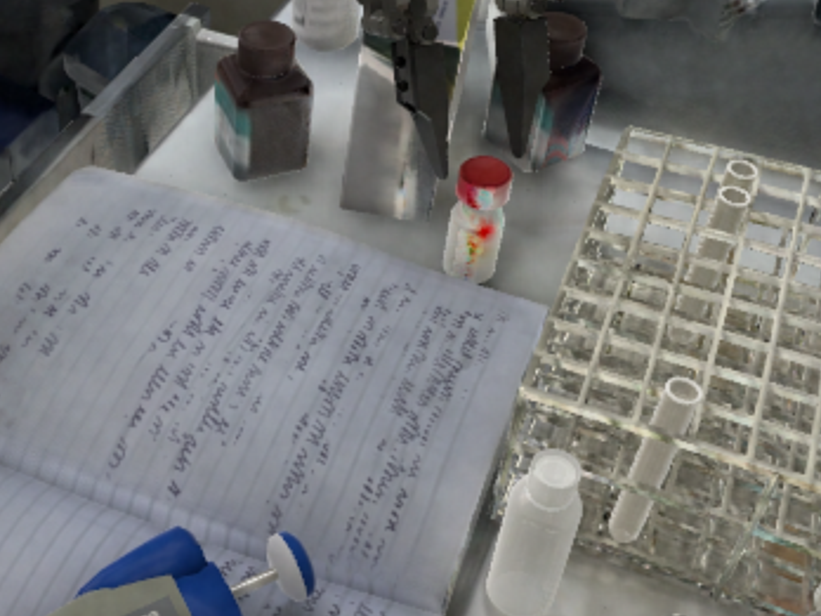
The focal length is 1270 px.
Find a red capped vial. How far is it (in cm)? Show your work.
Pixel: (468, 227)
Opposite edges: (446, 238), (498, 247)
Size in pixels = √((498 - 446)² + (247 - 238)²) = 53 px
Physical size ≈ 2.3 cm
Distance = focal length × physical size / size in pixels = 1270 × 2.3 / 53 = 55.1 cm
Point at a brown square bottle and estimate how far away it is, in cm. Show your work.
Pixel: (279, 135)
Opposite edges: (214, 115), (310, 119)
Size in pixels = √((310 - 214)² + (119 - 115)²) = 96 px
Physical size ≈ 4.8 cm
Distance = focal length × physical size / size in pixels = 1270 × 4.8 / 96 = 63.5 cm
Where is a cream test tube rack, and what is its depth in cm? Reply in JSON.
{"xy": [758, 508], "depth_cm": 41.7}
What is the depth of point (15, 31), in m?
1.707
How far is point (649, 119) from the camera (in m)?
0.623
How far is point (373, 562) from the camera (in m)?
0.439
